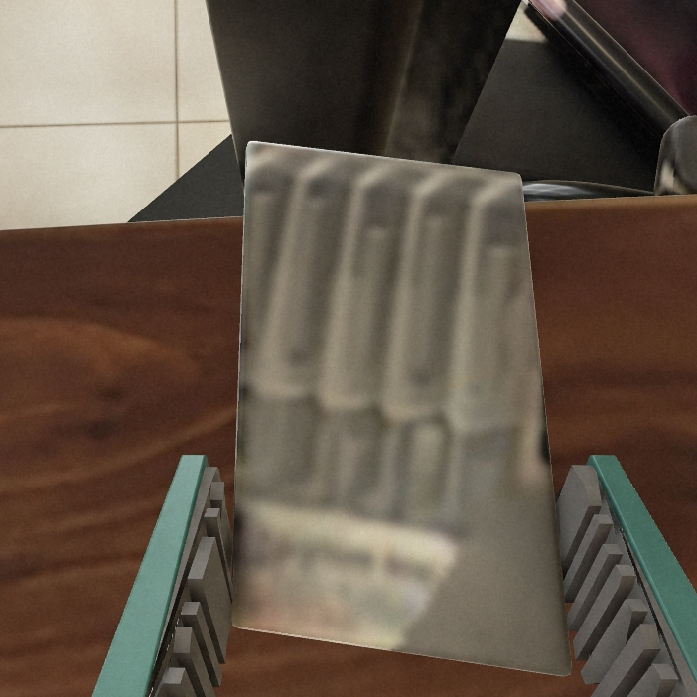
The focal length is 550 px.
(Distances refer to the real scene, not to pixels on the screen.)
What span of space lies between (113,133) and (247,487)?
50.27 inches

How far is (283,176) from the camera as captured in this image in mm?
111

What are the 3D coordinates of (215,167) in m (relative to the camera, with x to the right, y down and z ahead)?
(-0.178, -0.242, 0.737)

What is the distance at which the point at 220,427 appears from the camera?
0.614 ft

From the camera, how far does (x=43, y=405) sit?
0.18 metres

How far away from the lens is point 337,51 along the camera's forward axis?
0.857 ft

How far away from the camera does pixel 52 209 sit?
3.673 ft

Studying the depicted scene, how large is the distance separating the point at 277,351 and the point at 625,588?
0.07 m

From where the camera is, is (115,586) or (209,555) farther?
(115,586)

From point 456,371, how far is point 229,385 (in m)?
0.11

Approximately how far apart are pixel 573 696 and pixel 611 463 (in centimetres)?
12.7

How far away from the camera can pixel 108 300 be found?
0.20 m

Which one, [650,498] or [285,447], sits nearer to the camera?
[285,447]

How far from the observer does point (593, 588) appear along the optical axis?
0.08 meters

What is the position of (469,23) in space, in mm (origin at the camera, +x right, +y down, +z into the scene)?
(61, -165, 282)

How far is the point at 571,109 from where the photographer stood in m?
0.71

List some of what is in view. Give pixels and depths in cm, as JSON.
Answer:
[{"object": "grey rectangular block", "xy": [368, 338], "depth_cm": 10.4}]

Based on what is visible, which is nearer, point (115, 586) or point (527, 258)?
point (527, 258)
